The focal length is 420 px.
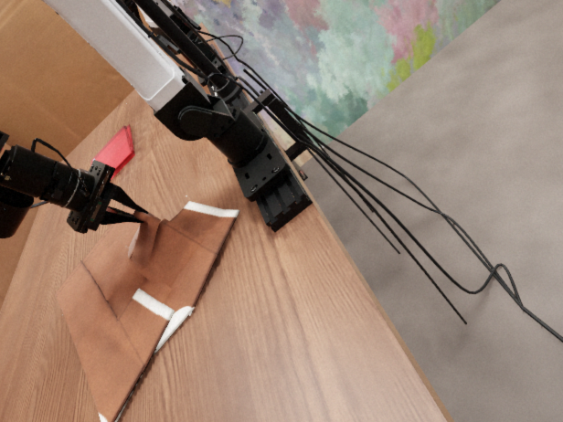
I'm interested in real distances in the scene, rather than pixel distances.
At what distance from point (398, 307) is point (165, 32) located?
94.4 centimetres

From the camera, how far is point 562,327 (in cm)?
97.5

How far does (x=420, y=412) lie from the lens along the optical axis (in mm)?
308

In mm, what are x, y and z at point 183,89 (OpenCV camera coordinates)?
(-122, -149, 505)

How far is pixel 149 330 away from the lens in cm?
54.5

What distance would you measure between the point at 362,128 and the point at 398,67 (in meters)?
0.29

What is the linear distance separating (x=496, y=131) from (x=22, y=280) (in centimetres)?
145.6

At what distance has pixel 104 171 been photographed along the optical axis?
1.841 feet

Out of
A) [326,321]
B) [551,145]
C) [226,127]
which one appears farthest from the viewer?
[551,145]

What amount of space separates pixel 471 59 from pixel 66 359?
1681 millimetres

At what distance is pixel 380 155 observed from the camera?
1650 mm

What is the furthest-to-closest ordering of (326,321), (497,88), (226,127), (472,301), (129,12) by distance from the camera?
(497,88)
(472,301)
(226,127)
(129,12)
(326,321)

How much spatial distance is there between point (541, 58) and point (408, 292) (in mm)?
918

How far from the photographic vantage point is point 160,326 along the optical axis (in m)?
0.54

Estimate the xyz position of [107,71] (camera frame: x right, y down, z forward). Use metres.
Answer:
(-0.631, -0.502, 1.453)

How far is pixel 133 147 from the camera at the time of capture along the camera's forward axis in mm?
1095

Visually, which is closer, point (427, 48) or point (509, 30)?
point (509, 30)

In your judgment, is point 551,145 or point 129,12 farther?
point 551,145

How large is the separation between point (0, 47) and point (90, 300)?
111.2 centimetres

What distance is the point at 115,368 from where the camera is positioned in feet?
1.77

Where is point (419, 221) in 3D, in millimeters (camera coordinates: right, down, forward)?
(425, 32, 1363)

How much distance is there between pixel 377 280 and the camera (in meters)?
1.32

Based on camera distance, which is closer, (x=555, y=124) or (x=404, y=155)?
(x=555, y=124)
